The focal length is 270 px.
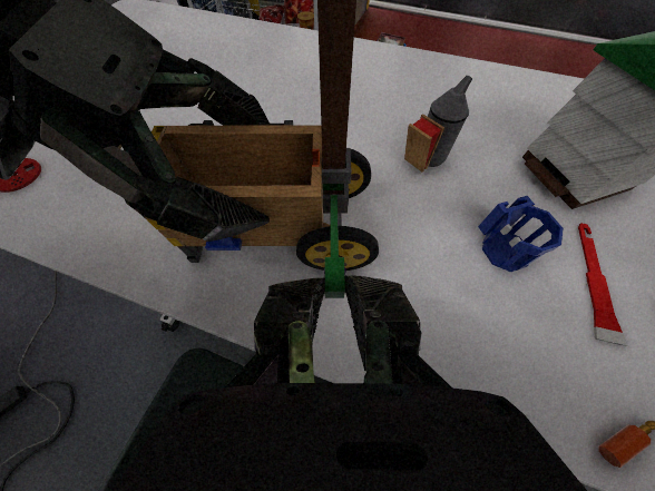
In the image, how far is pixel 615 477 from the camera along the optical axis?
0.707 feet

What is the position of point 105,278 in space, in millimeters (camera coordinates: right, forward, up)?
(-242, 299, -35)

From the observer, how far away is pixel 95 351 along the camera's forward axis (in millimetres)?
1006

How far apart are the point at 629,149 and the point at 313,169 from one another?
1.044ft

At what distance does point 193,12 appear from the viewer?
59.5 cm

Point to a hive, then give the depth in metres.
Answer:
(604,120), 0.281 metres

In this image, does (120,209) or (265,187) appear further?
(120,209)

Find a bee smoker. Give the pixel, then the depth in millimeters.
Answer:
(421, 138), 310 millimeters

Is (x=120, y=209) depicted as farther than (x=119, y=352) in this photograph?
No

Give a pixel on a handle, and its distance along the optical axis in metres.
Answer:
(334, 106), 0.170 metres

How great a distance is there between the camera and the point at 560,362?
0.255m

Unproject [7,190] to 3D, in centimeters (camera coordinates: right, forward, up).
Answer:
(-41.3, 35.4, 7.2)

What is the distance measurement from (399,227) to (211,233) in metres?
0.216

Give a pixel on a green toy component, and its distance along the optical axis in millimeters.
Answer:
[332, 288], 185 millimeters

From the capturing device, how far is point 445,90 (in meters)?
0.456

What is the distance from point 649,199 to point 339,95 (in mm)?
445

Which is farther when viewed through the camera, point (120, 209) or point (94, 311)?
point (94, 311)

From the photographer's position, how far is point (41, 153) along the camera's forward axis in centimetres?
39.1

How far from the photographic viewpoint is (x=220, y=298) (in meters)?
0.287

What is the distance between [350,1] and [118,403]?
4.094 ft

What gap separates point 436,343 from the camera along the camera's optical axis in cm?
26.4

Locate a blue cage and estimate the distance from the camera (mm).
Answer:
(495, 231), 290 mm
